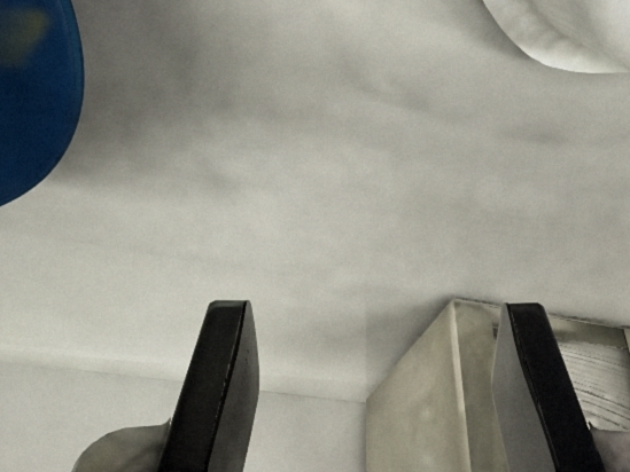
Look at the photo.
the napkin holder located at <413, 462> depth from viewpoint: 37.9 cm
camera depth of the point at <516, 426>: 10.0 cm
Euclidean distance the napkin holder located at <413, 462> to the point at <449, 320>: 8.7 cm
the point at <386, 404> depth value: 44.3 cm
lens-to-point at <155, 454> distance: 9.0 cm
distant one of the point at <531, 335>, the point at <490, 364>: the point at <490, 364>
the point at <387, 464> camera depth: 42.0 cm
